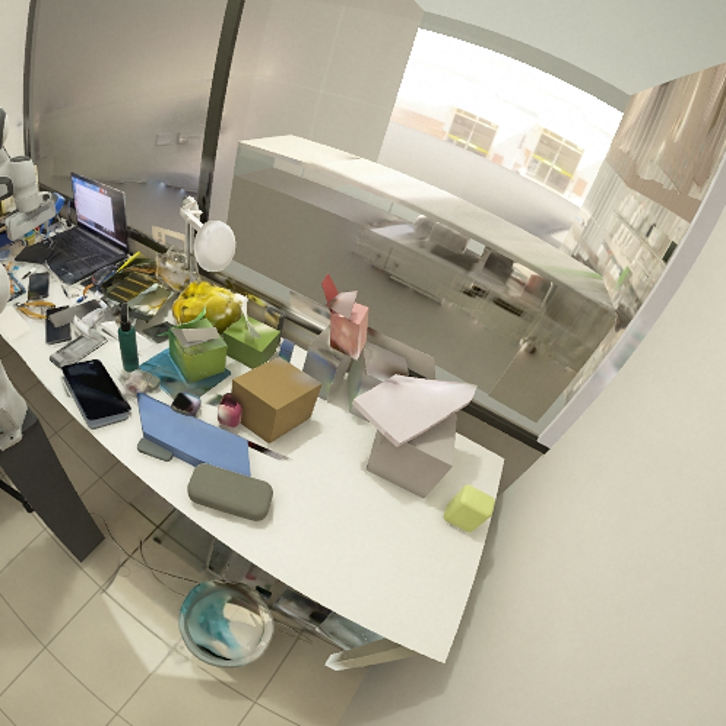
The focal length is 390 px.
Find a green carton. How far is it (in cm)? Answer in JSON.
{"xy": [199, 354], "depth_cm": 84.2}
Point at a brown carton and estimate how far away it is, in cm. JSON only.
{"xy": [282, 405], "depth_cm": 75.9}
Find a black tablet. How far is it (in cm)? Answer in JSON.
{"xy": [97, 393], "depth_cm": 77.3}
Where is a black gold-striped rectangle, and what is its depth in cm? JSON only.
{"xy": [136, 287], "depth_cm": 99.1}
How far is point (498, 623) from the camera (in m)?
0.590
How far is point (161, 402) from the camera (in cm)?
80.0
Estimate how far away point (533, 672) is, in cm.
39.2
